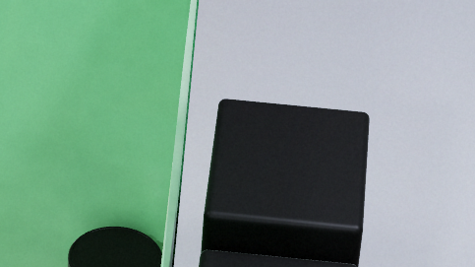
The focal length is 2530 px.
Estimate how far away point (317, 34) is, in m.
3.423
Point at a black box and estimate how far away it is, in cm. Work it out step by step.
Position in the image: (287, 197)
Edges: (208, 175), (365, 190)
Apparent size = sqrt((365 - 208)^2 + (190 - 175)^2) = 158 px
Physical size: about 16.5 cm
Depth = focal length * physical size / apparent size = 2530 * 16.5 / 158 = 264.2 cm
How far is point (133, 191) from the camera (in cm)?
282.0
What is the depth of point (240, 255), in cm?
261.8
